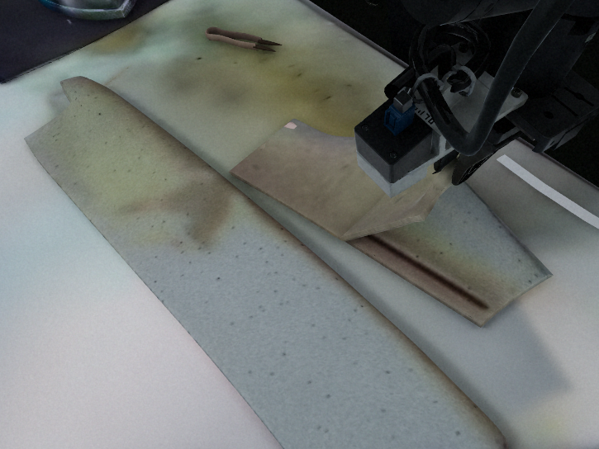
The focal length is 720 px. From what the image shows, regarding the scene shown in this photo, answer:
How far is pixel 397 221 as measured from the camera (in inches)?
20.22

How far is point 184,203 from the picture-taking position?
0.666 metres

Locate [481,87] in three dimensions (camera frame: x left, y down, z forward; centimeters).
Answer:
(-9.9, -7.4, 38.9)

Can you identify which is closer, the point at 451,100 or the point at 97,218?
the point at 451,100

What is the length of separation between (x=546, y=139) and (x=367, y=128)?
0.323 feet

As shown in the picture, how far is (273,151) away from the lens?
28.06 inches

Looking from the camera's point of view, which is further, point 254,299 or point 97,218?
point 97,218

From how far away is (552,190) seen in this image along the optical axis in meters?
0.621

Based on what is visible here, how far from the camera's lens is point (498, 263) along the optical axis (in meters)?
0.575

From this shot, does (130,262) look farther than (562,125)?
Yes

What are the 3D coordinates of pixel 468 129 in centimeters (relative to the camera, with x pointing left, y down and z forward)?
(-9.0, -5.1, 38.3)

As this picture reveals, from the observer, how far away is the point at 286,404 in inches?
20.48

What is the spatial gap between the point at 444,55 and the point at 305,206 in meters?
0.294

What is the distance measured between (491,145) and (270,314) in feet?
0.769

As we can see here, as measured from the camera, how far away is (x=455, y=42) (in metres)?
0.414

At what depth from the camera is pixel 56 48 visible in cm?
93.5

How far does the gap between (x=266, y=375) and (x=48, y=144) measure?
1.324 ft
